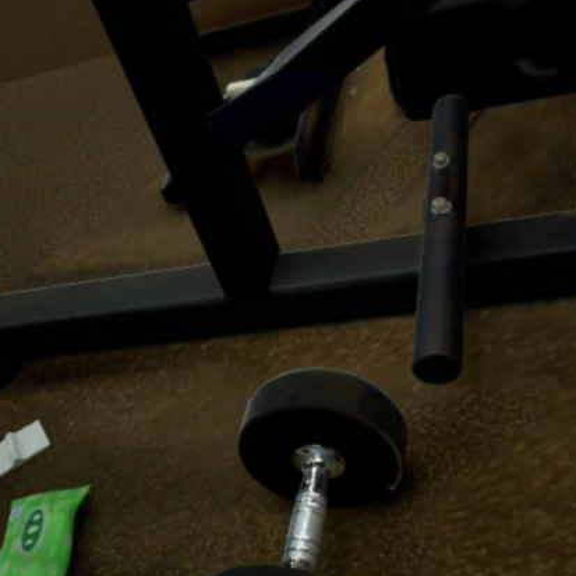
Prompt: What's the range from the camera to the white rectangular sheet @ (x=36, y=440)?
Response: 1043 mm

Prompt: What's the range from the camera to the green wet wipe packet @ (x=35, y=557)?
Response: 872 mm

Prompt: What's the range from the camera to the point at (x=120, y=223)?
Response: 1355 mm

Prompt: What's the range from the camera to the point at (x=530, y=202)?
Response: 1102 mm

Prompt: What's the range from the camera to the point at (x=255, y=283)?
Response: 1006 mm

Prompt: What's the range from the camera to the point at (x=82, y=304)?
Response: 1107 mm

